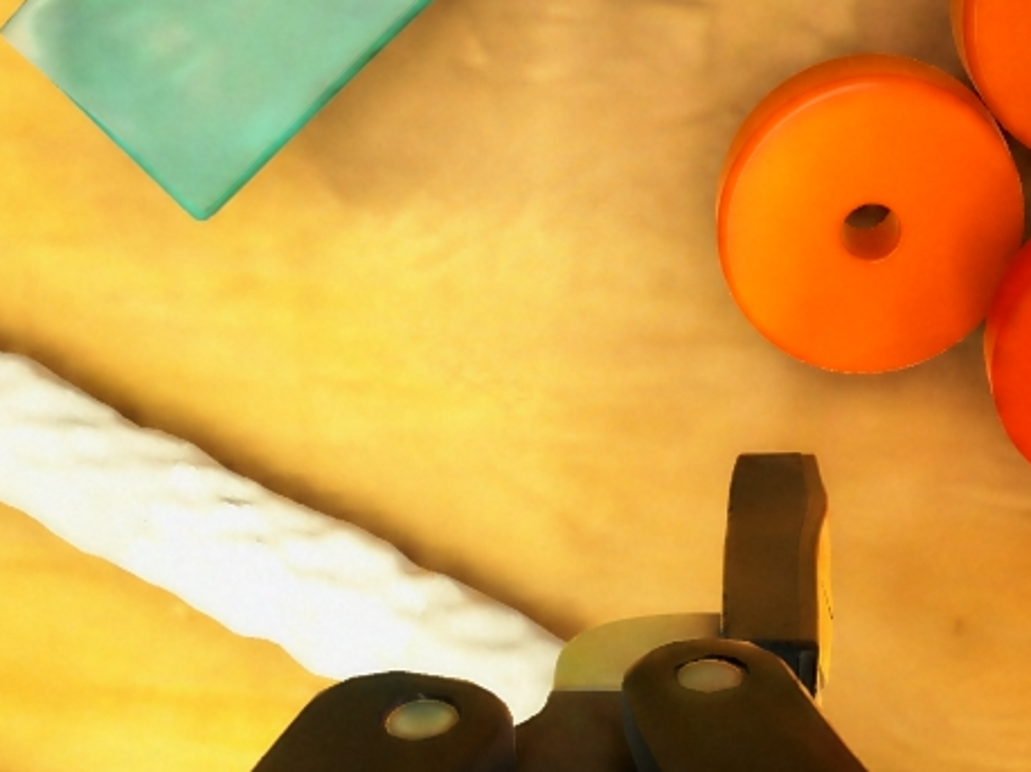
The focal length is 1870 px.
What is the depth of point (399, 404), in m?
0.242
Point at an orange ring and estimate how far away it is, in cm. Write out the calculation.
Location: (879, 102)
Opposite edges: (870, 54), (870, 373)
Apparent size = 373 - 54 = 319 px
Physical size: about 3.8 cm
Distance = focal length * physical size / apparent size = 1870 * 3.8 / 319 = 22.3 cm
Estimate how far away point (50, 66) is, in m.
0.185
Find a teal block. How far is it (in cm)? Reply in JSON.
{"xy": [169, 43], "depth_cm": 18.4}
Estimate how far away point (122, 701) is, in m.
0.263
